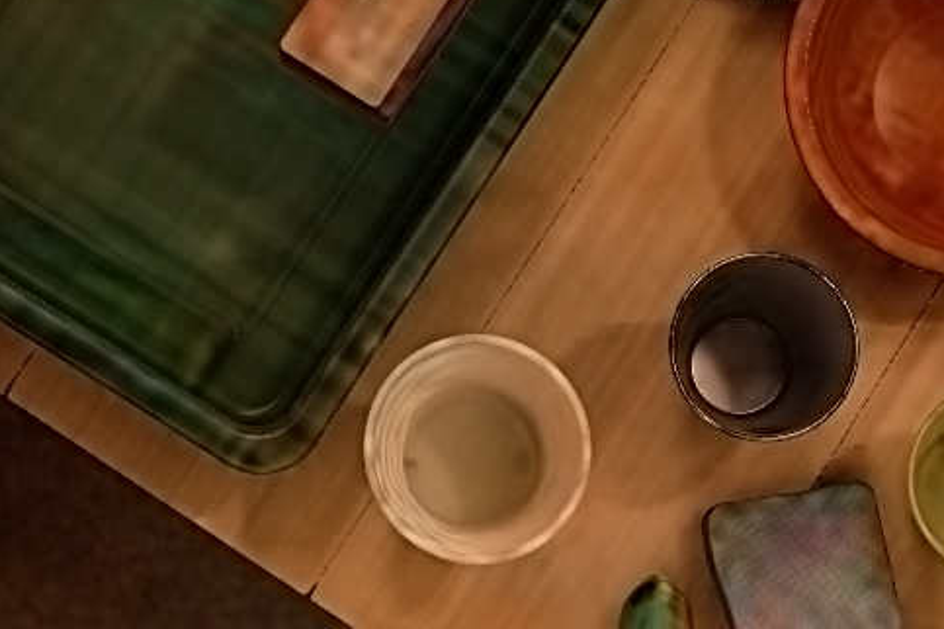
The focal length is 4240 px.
Operator: From where this photo was taken, how far away is the white round container? Tell me briefly.
Robot: 1.77m, roughly.
Operator: width of the dark cup? Tell me briefly.
Robot: Somewhere near 0.08m.
Operator: What's the white round container's width? Tell me briefly.
Robot: The white round container: about 0.09m.
Operator: What's the 3D distance the dark cup located at (767, 362) to the white round container located at (518, 460)? Tell me briefly.
Robot: Just about 0.11m.
